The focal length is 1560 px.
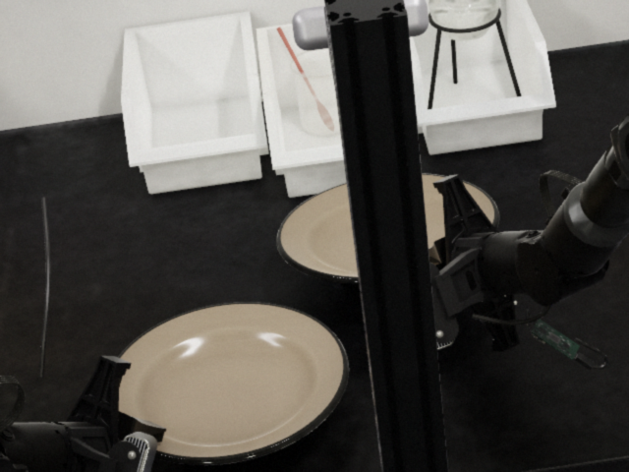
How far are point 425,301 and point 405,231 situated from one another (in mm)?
46

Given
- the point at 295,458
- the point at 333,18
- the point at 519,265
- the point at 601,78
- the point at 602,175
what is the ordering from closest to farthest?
1. the point at 333,18
2. the point at 602,175
3. the point at 519,265
4. the point at 295,458
5. the point at 601,78

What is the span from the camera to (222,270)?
1.685 m

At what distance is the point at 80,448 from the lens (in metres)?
1.258

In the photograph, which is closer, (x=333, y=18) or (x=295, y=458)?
(x=333, y=18)

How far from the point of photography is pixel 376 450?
142.1 cm

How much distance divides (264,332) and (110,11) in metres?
0.588

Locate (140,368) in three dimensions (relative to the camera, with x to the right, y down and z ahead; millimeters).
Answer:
(-166, 126, 1486)

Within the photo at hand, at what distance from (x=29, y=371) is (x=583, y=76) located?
79.6 centimetres

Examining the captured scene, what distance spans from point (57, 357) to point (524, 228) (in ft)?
1.687

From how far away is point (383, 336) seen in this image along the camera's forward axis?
91.0 centimetres

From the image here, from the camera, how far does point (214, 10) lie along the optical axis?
6.352 feet

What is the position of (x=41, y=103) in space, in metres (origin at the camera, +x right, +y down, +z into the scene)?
(-0.347, -0.168, 1.986)

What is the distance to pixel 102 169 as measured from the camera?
6.206ft

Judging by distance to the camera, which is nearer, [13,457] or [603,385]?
[13,457]

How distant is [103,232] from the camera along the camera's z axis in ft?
5.825

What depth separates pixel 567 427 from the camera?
4.651 ft
